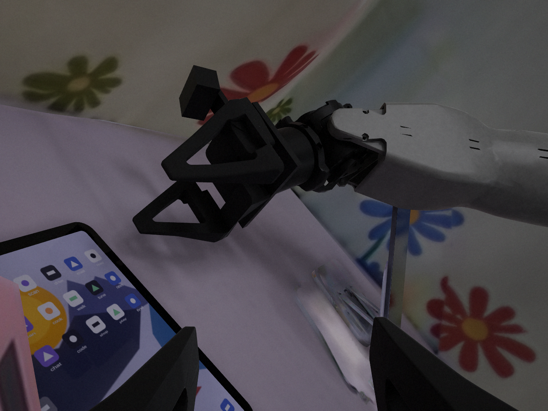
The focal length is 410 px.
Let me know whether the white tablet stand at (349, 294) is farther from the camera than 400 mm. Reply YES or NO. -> YES
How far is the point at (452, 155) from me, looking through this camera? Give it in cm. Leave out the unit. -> 40.4
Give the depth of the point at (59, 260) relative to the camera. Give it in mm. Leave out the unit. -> 274
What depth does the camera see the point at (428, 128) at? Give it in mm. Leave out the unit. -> 410
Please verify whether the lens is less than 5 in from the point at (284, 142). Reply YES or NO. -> NO
